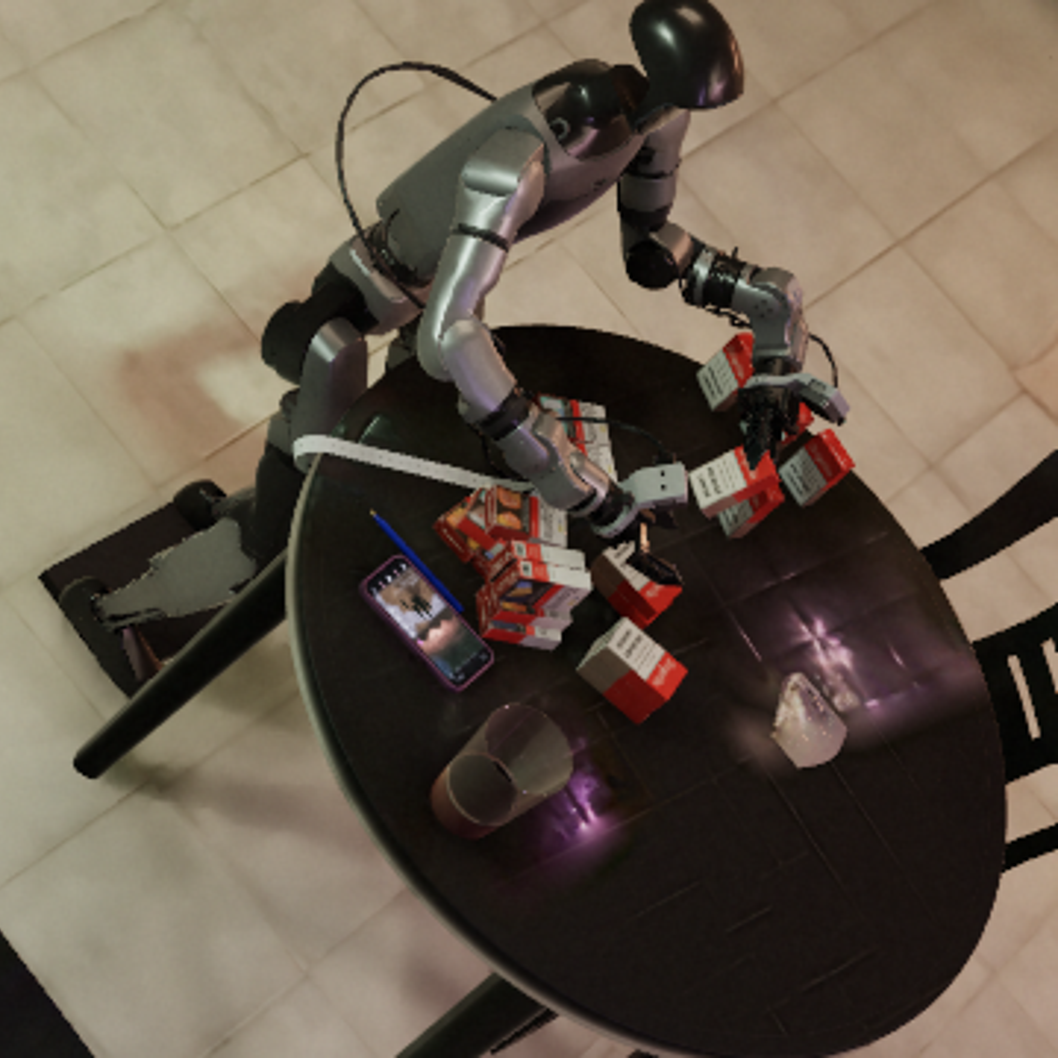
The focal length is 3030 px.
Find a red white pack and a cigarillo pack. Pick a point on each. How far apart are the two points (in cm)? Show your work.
Red white pack: pixel (536, 583), depth ≈ 330.1 cm
Cigarillo pack: pixel (648, 656), depth ≈ 334.9 cm
Difference across the image ≈ 15.4 cm
Depth difference = 334.9 − 330.1 = 4.8 cm
Distance = √(difference across the image² + depth difference²) = √(15.4² + 4.8²) = 16.1 cm
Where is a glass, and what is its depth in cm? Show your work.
Location: (495, 765)
Edges: (447, 831), (555, 723)
Size in pixels = √((555 − 447)² + (831 − 723)²) = 153 px
Real size ≈ 16.3 cm
Distance from the camera = focal length × real size / size in pixels = 3030 × 16.3 / 153 = 322.8 cm
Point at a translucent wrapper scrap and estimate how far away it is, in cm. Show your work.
Location: (806, 742)
Edges: (779, 694), (830, 757)
Size in pixels = √((830 − 779)² + (757 − 694)²) = 81 px
Real size ≈ 9.2 cm
Distance from the camera = focal length × real size / size in pixels = 3030 × 9.2 / 81 = 344.1 cm
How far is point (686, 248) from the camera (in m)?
3.52
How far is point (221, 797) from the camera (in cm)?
404.2
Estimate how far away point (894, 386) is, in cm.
503.6
